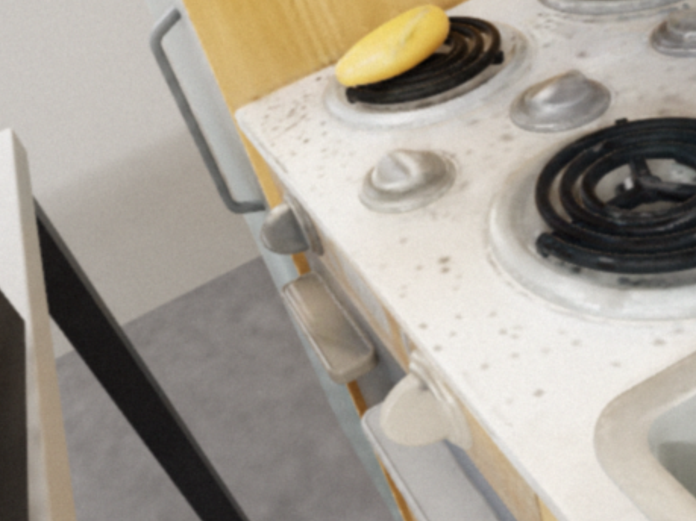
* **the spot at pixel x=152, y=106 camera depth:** 138 cm.
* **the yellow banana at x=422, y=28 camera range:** 42 cm.
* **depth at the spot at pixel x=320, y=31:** 51 cm.
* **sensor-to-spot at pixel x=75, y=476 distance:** 128 cm.
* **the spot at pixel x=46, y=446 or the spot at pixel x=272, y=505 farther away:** The spot at pixel x=272, y=505.
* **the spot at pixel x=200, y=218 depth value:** 154 cm.
